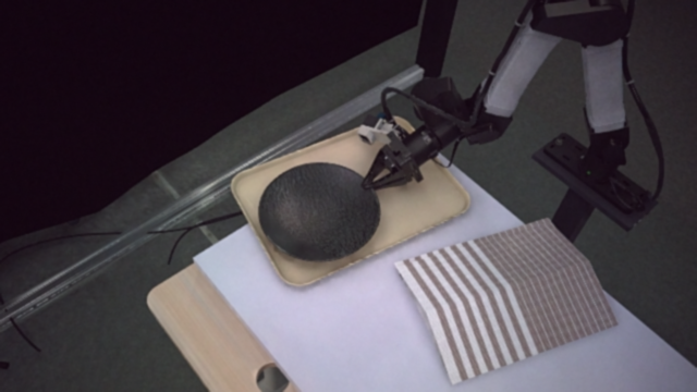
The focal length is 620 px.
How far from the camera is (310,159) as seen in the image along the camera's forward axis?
117.3 centimetres

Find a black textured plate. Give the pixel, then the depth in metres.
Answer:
[307, 218], 1.066 metres

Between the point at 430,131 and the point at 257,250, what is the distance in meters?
0.361

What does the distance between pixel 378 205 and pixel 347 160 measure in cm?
14.8

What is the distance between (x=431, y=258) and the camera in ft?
3.434

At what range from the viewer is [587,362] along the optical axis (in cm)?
95.7

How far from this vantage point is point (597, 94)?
3.239ft

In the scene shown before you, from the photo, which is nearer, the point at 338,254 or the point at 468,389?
the point at 468,389

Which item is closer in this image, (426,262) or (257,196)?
(426,262)

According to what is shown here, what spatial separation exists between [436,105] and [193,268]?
0.489 meters

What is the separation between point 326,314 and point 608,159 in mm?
554

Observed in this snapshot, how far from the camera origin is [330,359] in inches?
36.76

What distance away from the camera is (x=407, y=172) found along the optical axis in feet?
3.509

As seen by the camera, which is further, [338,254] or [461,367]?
[338,254]

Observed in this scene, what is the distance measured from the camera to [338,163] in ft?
3.838

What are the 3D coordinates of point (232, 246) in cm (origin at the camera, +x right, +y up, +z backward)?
(-19.7, -8.6, -104.7)

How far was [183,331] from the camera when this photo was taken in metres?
0.970

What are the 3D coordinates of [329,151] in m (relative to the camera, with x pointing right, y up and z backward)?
(-0.037, 0.085, -1.187)
